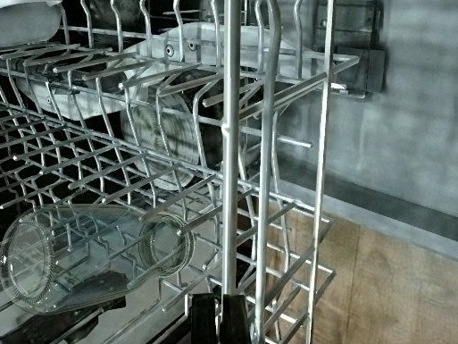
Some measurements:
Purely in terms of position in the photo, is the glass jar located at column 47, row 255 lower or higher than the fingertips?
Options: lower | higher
higher
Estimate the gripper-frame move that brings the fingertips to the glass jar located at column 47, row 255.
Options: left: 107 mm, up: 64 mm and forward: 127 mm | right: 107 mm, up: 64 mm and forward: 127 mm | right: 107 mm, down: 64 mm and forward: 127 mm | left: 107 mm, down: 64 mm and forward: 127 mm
left: 107 mm, down: 64 mm and forward: 127 mm
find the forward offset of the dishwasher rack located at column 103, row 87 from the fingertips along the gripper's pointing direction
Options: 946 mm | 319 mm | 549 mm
319 mm
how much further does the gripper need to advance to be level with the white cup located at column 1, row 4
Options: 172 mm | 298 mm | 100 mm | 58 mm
298 mm
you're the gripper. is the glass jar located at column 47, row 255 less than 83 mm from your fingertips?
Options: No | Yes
No
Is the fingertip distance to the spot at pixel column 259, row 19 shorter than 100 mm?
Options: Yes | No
No
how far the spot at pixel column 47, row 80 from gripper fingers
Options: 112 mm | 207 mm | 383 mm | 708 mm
383 mm
